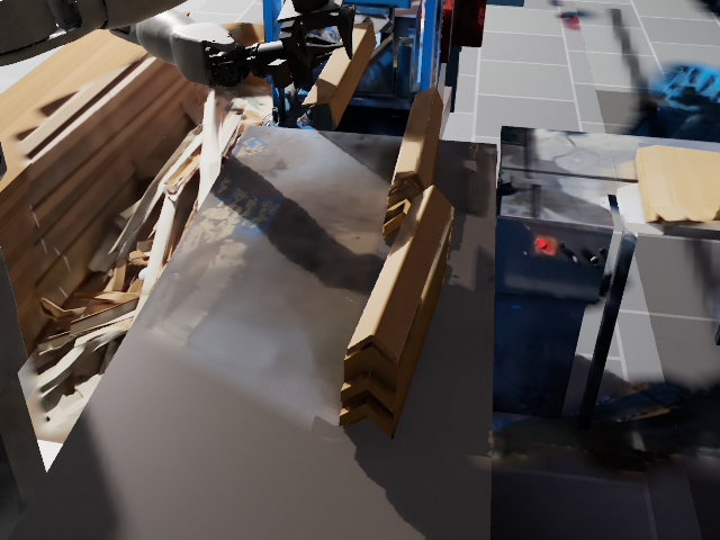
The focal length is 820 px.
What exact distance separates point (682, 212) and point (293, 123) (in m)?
1.053

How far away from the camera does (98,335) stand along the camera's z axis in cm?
277.5

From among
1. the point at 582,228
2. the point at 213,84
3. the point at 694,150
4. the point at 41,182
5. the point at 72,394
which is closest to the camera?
the point at 213,84

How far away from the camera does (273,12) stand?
1823mm

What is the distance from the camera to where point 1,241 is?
269.5 cm

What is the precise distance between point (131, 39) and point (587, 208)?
127.4cm

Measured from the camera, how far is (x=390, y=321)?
998 millimetres

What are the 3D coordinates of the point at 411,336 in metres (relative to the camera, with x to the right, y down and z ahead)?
(0.065, 0.085, 1.040)

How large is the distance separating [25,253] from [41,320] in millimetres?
259

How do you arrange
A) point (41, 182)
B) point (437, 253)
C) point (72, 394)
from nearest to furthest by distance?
point (437, 253), point (72, 394), point (41, 182)

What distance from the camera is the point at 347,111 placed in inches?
118.04

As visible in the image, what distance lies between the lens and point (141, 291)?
3105 millimetres

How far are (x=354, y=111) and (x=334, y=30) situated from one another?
3.353 ft

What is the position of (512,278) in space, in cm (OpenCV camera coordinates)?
(43.3, 2.4, 231.9)

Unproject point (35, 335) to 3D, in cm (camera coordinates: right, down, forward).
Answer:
(-114.5, 23.2, 287.9)

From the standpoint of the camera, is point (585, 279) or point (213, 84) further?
point (585, 279)

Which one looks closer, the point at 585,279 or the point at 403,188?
the point at 403,188

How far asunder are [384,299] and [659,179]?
1521 mm

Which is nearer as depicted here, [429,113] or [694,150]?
[429,113]

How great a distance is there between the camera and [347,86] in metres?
1.330

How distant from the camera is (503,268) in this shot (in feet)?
7.559

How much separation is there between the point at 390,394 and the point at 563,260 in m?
1.390

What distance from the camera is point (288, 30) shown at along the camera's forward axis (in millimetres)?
1285
